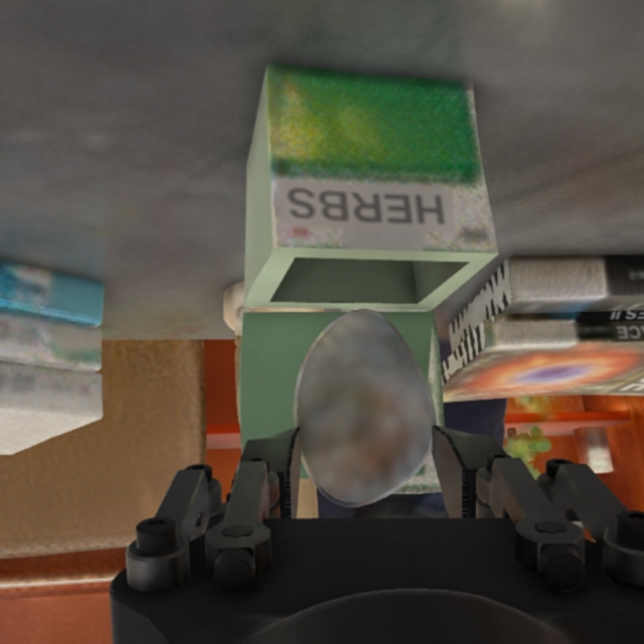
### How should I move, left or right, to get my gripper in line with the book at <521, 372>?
right

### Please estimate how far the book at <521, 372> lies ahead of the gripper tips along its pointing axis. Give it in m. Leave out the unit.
0.316

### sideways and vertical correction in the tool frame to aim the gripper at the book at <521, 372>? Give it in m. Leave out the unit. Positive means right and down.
(0.131, 0.049)

